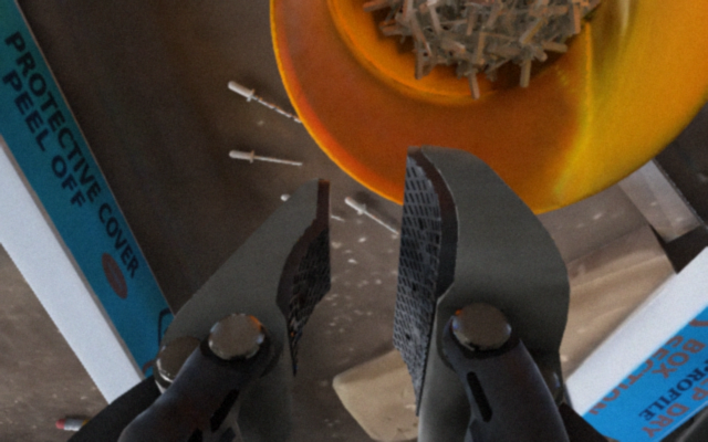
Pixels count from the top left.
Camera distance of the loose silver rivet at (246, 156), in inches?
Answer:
Roughly 10.7 inches from the viewpoint.
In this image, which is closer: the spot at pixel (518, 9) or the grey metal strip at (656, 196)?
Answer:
That's the spot at pixel (518, 9).
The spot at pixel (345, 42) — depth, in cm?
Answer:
Roughly 23.1 centimetres.
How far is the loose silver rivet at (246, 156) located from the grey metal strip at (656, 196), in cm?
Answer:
Best guess: 19.4 centimetres.
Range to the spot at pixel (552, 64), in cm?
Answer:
Roughly 23.6 centimetres.
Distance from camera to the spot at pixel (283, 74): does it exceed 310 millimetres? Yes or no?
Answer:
no
